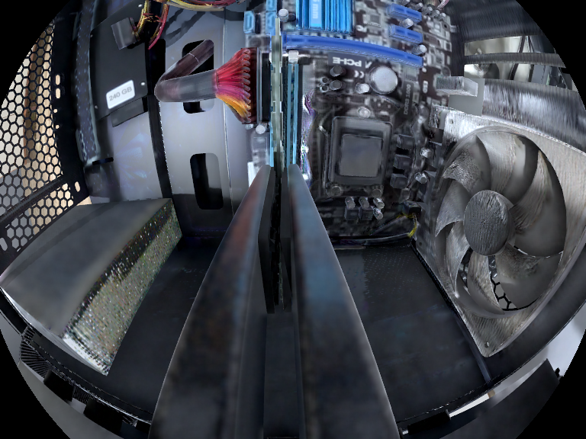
Farther one, point 344,347 or the main power plug at 244,81?
=> the main power plug at 244,81
From where this photo was taken, how far away is point 416,379?
=> 9 centimetres
How far does the main power plug at 244,81 sit from point 193,53?
=> 7 centimetres
